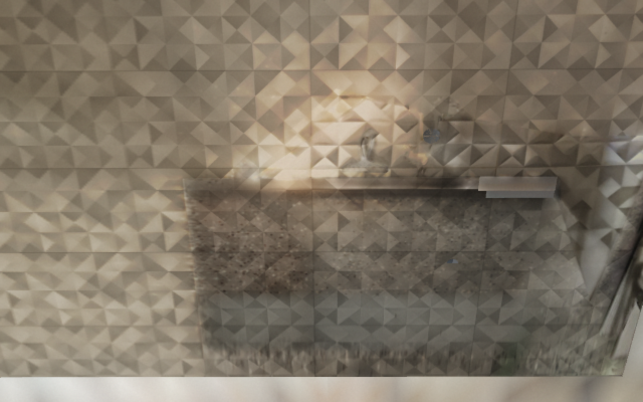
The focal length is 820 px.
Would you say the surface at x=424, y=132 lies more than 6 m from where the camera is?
no
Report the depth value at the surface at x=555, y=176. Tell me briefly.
Approximately 2.60 m.
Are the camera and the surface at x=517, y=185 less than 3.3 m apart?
yes
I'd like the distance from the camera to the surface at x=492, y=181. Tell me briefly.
2.61 m from the camera.
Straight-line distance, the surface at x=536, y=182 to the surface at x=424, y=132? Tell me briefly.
Approximately 0.41 m.
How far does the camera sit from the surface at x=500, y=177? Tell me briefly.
2.60 m, roughly.
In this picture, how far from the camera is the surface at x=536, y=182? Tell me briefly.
2.61 m from the camera.
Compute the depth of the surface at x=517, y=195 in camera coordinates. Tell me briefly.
Maybe 2.64 m.
